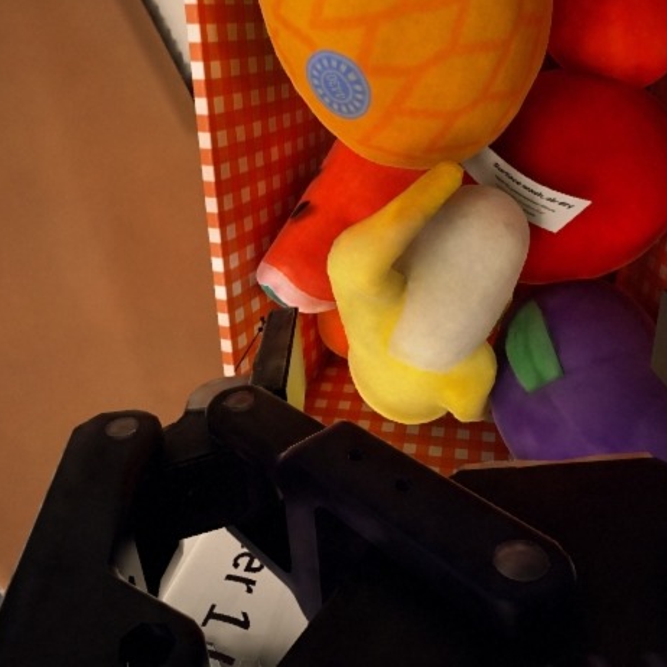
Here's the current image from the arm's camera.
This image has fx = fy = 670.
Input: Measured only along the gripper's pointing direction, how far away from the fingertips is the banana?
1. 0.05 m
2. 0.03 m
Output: 2
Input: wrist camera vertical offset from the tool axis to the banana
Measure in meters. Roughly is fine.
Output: 0.02 m down
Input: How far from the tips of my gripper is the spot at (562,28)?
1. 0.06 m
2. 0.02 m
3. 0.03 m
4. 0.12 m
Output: 4
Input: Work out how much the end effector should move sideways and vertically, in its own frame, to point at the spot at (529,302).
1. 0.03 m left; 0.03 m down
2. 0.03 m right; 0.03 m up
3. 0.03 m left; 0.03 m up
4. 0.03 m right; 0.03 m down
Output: 4
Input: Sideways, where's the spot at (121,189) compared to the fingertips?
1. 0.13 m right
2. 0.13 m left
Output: 2
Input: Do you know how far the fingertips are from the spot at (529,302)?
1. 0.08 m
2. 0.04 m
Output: 1
